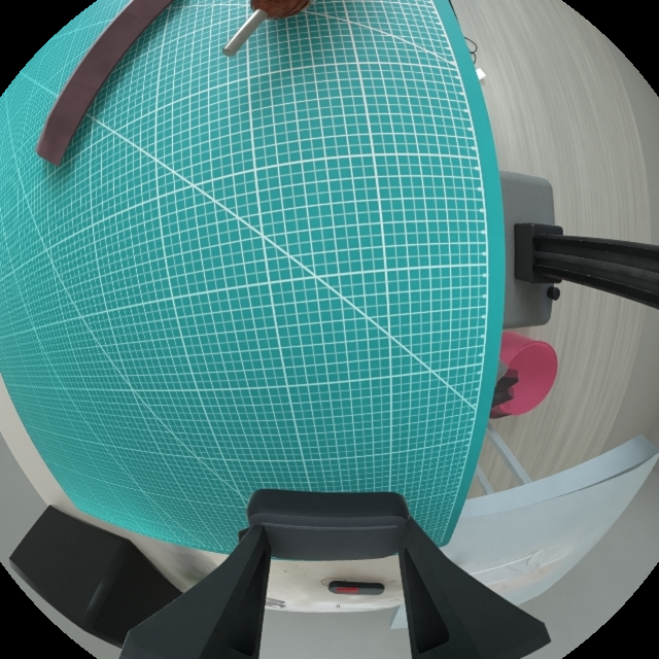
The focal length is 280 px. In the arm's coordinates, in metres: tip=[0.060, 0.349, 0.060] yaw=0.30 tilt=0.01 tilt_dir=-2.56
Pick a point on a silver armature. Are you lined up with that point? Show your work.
Silver armature: pixel (246, 31)
Spot straight below the gripper: (334, 448)
Gap right in the image: about -0.037 m
Gap up in the image: about 0.208 m
Image right, in the arm's axes = (cos(yaw), sin(yaw)) = (cos(0.30), sin(0.30)) = (0.955, 0.296)
Image up, in the arm's axes = (-sin(yaw), cos(yaw)) = (-0.296, 0.955)
Move = gap right * image right + gap up * image up = -0.037 * (0.955, 0.296) + 0.208 * (-0.296, 0.955) = (-0.097, 0.188) m
Goal = tip + move = (0.060, 0.349) + (-0.097, 0.188) = (-0.037, 0.537) m
Distance to move = sqrt((-0.097)^2 + 0.188^2) = 0.212 m
Lined up (within 0.02 m)? 0.212 >= 0.02, so no
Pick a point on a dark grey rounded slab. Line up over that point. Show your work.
Dark grey rounded slab: pixel (374, 590)
Spot straight below the gripper: (334, 448)
Gap right in the image: about 0.045 m
Gap up in the image: about -0.223 m
Image right, in the arm's axes = (cos(yaw), sin(yaw)) = (cos(0.30), sin(0.30)) = (0.955, 0.296)
Image up, in the arm's axes = (-sin(yaw), cos(yaw)) = (-0.296, 0.955)
Move = gap right * image right + gap up * image up = 0.045 * (0.955, 0.296) + (-0.223) * (-0.296, 0.955) = (0.109, -0.200) m
Goal = tip + move = (0.060, 0.349) + (0.109, -0.200) = (0.169, 0.149) m
Distance to move = sqrt(0.109^2 + (-0.200)^2) = 0.228 m
Already lined up (within 0.02 m)? 0.228 >= 0.02, so no
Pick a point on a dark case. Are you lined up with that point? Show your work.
Dark case: pixel (104, 548)
Spot straight below the gripper: (334, 448)
Gap right in the image: about -0.276 m
Gap up in the image: about -0.201 m
Image right, in the arm's axes = (cos(yaw), sin(yaw)) = (cos(0.30), sin(0.30)) = (0.955, 0.296)
Image up, in the arm's axes = (-sin(yaw), cos(yaw)) = (-0.296, 0.955)
Move = gap right * image right + gap up * image up = -0.276 * (0.955, 0.296) + (-0.201) * (-0.296, 0.955) = (-0.204, -0.274) m
Goal = tip + move = (0.060, 0.349) + (-0.204, -0.274) = (-0.144, 0.075) m
Distance to move = sqrt((-0.204)^2 + (-0.274)^2) = 0.342 m
Lined up (within 0.02 m)? 0.342 >= 0.02, so no
